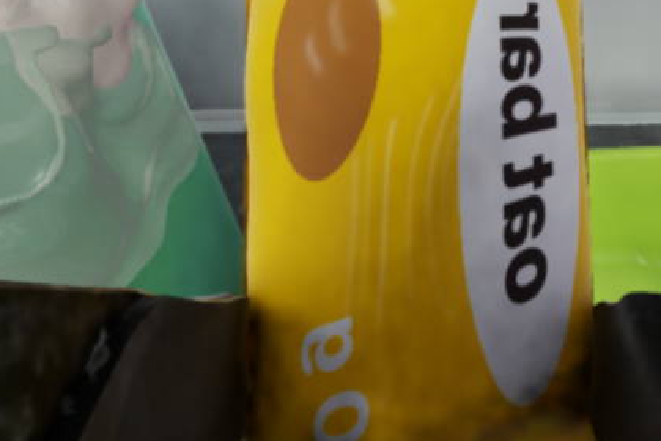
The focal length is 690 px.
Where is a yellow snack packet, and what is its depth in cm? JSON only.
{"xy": [369, 158], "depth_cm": 9.2}
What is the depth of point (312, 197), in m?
0.097
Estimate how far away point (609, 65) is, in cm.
50.5
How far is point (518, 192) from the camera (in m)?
0.098
